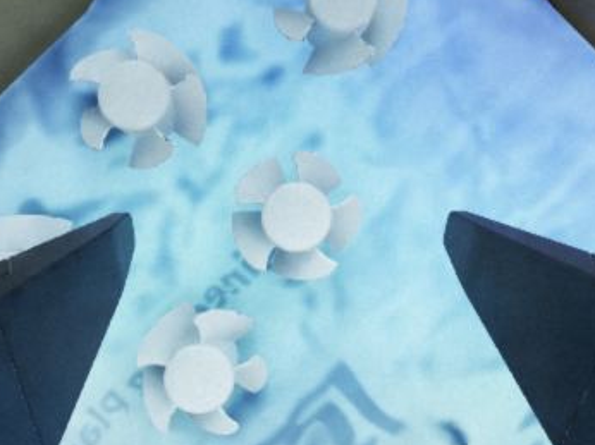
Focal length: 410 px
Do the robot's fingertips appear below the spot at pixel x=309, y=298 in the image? No.
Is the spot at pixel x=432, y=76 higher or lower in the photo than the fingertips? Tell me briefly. In the photo, the spot at pixel x=432, y=76 appears higher than the fingertips.
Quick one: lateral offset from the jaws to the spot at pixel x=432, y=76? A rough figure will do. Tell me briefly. Just about 0.07 m to the right.
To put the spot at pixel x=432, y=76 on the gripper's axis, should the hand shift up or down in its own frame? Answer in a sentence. Shift up.
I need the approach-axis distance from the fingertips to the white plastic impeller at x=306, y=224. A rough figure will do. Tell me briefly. 0.02 m along the approach axis.
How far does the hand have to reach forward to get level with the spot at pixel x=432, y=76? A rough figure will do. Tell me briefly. About 0.08 m along the axis.
